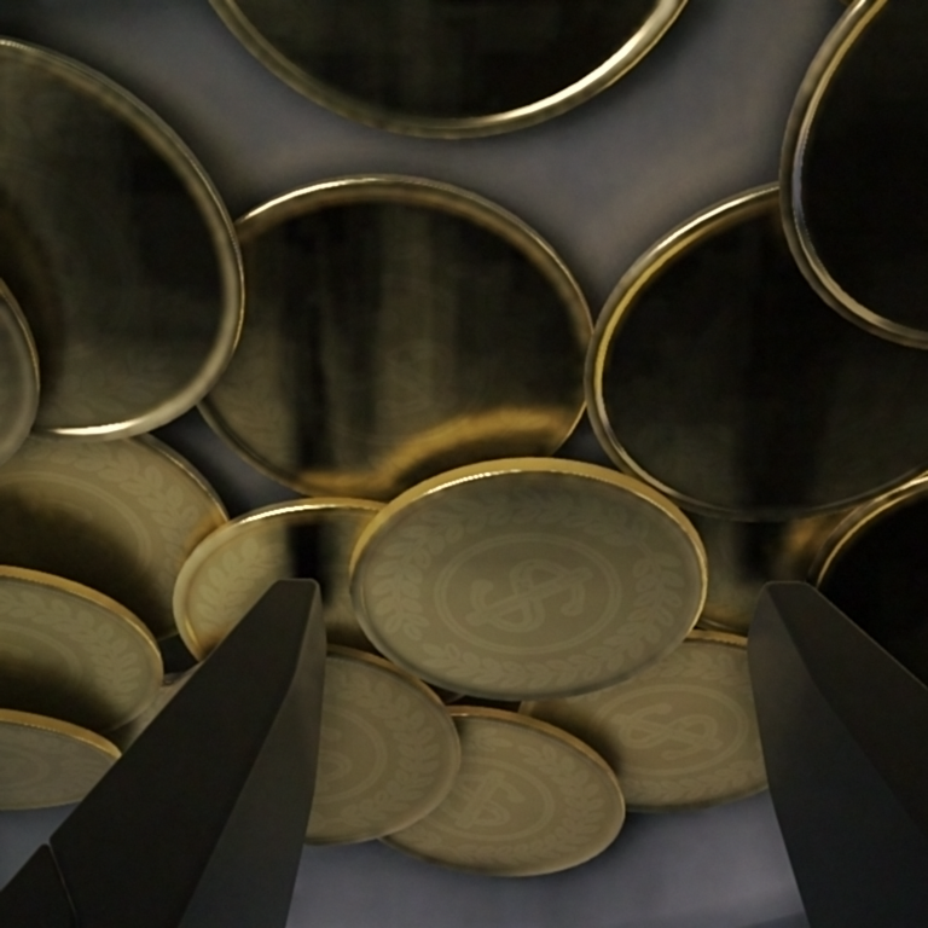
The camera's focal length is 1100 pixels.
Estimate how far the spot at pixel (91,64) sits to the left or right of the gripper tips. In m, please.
It comes to 0.033m left.

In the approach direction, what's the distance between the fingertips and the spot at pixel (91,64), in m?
Estimated 0.007m.

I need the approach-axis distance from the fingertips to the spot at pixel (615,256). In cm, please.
Still 0.6cm.

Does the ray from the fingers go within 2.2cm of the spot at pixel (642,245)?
No.

